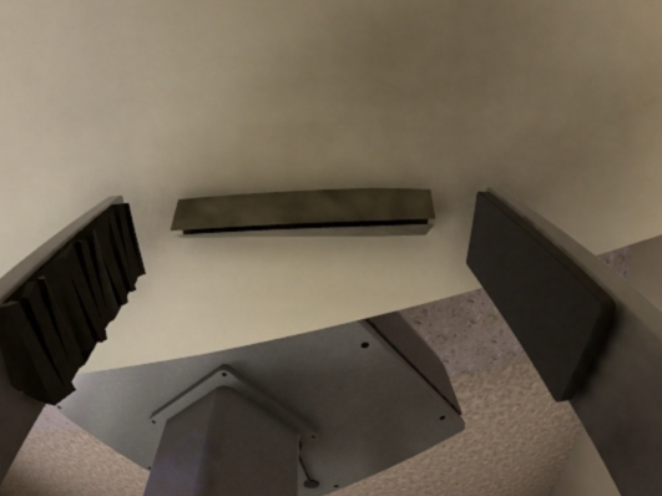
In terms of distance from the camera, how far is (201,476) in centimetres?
33.2

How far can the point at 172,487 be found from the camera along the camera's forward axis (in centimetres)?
34.3

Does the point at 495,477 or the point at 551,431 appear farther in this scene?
the point at 495,477

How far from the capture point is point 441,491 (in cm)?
139.6

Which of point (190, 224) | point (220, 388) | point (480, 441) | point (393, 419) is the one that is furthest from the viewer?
point (480, 441)

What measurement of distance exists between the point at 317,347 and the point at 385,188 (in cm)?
37.8

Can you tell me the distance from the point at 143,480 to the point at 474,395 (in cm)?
137.9

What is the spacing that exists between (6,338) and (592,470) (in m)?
1.857

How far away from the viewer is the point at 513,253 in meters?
0.068

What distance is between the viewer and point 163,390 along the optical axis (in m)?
0.474

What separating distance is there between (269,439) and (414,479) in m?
1.186

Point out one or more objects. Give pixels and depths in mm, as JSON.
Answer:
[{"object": "long thin bar", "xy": [294, 209], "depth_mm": 90}]

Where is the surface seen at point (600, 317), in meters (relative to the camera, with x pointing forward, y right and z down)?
(0.042, 0.036, 0.009)

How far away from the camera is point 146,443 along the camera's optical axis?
1.743 feet

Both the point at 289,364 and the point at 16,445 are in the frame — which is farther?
the point at 289,364

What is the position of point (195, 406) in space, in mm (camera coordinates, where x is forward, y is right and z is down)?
(456, -179, 209)

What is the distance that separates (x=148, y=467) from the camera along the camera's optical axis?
1.862ft

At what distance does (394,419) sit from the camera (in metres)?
0.516
